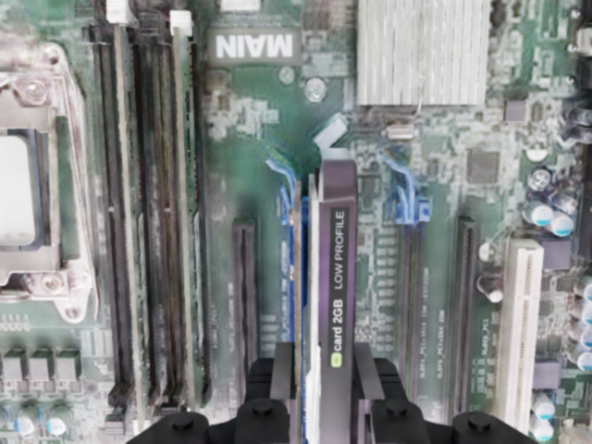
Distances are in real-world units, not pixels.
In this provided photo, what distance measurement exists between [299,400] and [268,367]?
0.019 metres

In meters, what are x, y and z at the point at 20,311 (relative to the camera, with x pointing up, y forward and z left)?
(-0.034, 0.241, 0.105)

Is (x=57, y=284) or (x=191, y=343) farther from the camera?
(x=57, y=284)

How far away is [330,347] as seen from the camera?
0.163m

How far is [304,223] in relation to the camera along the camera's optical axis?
8.78 inches

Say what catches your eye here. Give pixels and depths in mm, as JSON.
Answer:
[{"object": "green ram stick", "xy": [127, 67], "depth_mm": 202}, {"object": "gpu", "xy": [327, 324], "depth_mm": 162}]

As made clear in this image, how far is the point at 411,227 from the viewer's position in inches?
8.76

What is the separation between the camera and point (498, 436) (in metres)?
0.139

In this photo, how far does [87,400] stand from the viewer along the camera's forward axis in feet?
0.817

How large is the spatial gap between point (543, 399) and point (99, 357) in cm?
17.3

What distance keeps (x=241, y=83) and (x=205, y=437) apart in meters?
0.127

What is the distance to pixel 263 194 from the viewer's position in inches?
9.10

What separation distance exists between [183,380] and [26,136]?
0.107 m

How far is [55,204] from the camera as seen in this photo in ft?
0.720

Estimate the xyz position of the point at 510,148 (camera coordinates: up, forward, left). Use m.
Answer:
(0.027, 0.227, -0.077)

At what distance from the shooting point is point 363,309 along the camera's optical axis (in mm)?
241

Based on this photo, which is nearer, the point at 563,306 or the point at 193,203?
the point at 193,203
